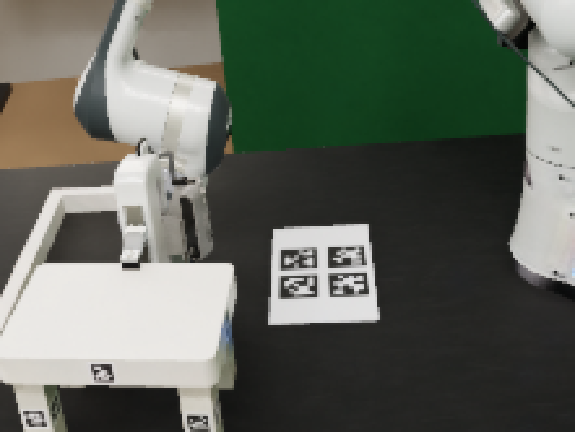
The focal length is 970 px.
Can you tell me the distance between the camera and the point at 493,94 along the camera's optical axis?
7.394 feet

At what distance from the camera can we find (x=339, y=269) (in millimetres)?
1243

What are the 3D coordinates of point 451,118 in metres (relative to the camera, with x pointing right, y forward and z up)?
(0.388, 2.348, 0.234)

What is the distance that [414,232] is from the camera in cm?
130.3

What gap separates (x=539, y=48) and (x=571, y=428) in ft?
1.329

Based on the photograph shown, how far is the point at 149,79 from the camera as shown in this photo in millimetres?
1089

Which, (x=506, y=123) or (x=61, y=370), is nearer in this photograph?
(x=61, y=370)

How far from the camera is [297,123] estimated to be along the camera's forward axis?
8.187ft

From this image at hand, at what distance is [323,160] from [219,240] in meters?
0.259

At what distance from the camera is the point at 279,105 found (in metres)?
2.479

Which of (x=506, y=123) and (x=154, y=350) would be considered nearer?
(x=154, y=350)

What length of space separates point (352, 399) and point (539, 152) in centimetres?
34.6

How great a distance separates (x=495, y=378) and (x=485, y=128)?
1336mm

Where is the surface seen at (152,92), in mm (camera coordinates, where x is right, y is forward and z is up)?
(-153, 1083, 139)

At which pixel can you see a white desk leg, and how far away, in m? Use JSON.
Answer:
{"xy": [199, 428], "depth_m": 0.918}

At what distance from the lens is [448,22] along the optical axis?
2.218m

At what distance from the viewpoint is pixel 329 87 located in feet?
7.932
